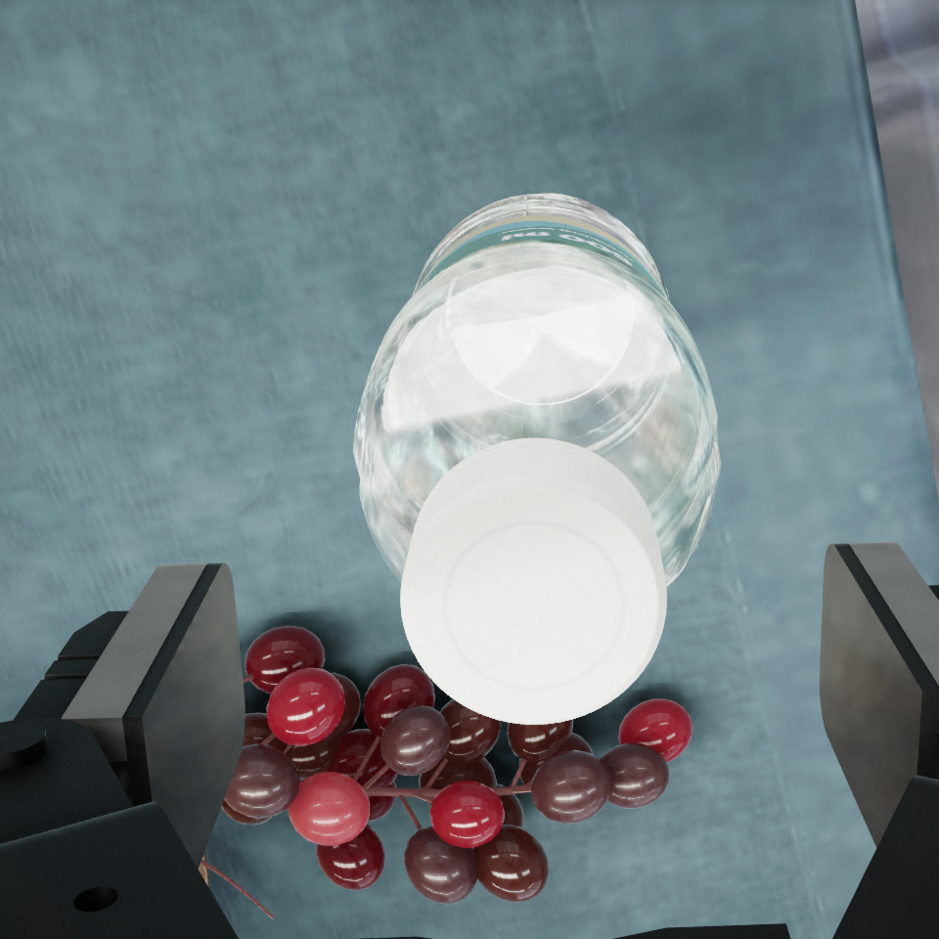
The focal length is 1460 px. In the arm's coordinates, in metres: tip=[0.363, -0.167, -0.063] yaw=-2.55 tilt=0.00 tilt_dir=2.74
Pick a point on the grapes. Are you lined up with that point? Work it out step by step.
Grapes: pixel (279, 741)
Where the gripper would land: (528, 572)
Gap right in the image ~ -0.070 m
Gap up in the image ~ -0.133 m
Image right, in the arm's axes = (cos(yaw), sin(yaw)) = (cos(-2.55), sin(-2.55)) = (-0.830, -0.558)
Image up, in the arm's axes = (-sin(yaw), cos(yaw)) = (0.558, -0.830)
Move = gap right * image right + gap up * image up = -0.070 * (-0.830, -0.558) + (-0.133) * (0.558, -0.830) = (-0.016, 0.149) m
Target = tip + move = (0.363, -0.167) + (-0.016, 0.149) = (0.347, -0.018) m
Length of the move = sqrt((-0.016)**2 + 0.149**2) = 0.150 m
Lined up (within 0.02 m)? 0.150 >= 0.02, so no
